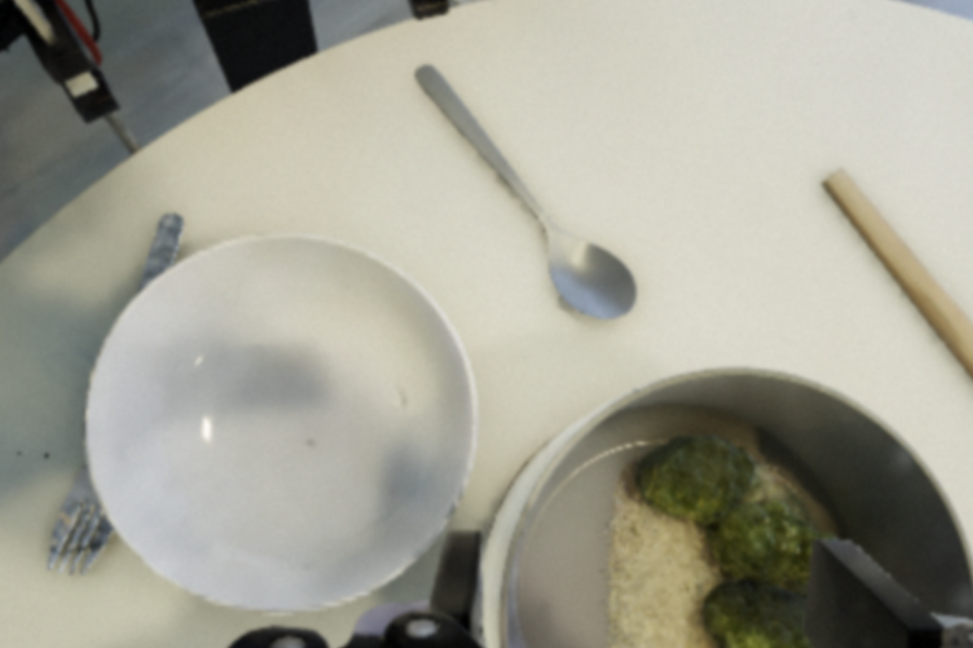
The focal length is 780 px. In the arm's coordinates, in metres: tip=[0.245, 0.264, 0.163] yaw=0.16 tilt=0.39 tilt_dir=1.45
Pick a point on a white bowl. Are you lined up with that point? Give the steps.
White bowl: pixel (237, 418)
Where the gripper would land: (503, 530)
Gap right in the picture: about -0.137 m
Gap up in the picture: about 0.054 m
Picture right, in the arm's axes = (cos(yaw), sin(yaw)) = (cos(0.16), sin(0.16)) = (0.987, 0.159)
Picture up, in the arm's axes = (-sin(yaw), cos(yaw)) = (-0.159, 0.987)
Move = gap right * picture right + gap up * picture up = -0.137 * (0.987, 0.159) + 0.054 * (-0.159, 0.987) = (-0.144, 0.032) m
Goal = tip + move = (0.245, 0.264) + (-0.144, 0.032) = (0.101, 0.296) m
Length of the move = sqrt((-0.144)^2 + 0.032^2) = 0.148 m
Lined up (within 0.02 m)? 0.148 >= 0.02, so no
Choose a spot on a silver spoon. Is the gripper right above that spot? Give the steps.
Silver spoon: pixel (584, 280)
Where the gripper would land: (503, 530)
Gap right in the picture: about 0.047 m
Gap up in the picture: about 0.140 m
Picture right, in the arm's axes = (cos(yaw), sin(yaw)) = (cos(0.16), sin(0.16)) = (0.987, 0.159)
Picture up, in the arm's axes = (-sin(yaw), cos(yaw)) = (-0.159, 0.987)
Move = gap right * picture right + gap up * picture up = 0.047 * (0.987, 0.159) + 0.140 * (-0.159, 0.987) = (0.024, 0.146) m
Goal = tip + move = (0.245, 0.264) + (0.024, 0.146) = (0.269, 0.410) m
Length of the move = sqrt(0.024^2 + 0.146^2) = 0.148 m
Lined up (within 0.02 m)? 0.148 >= 0.02, so no
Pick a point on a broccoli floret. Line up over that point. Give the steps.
Broccoli floret: pixel (712, 465)
Where the gripper would land: (503, 530)
Gap right in the picture: about 0.102 m
Gap up in the picture: about 0.034 m
Picture right, in the arm's axes = (cos(yaw), sin(yaw)) = (cos(0.16), sin(0.16)) = (0.987, 0.159)
Picture up, in the arm's axes = (-sin(yaw), cos(yaw)) = (-0.159, 0.987)
Move = gap right * picture right + gap up * picture up = 0.102 * (0.987, 0.159) + 0.034 * (-0.159, 0.987) = (0.095, 0.050) m
Goal = tip + move = (0.245, 0.264) + (0.095, 0.050) = (0.340, 0.314) m
Length of the move = sqrt(0.095^2 + 0.050^2) = 0.107 m
Already lined up (within 0.02 m)? 0.107 >= 0.02, so no
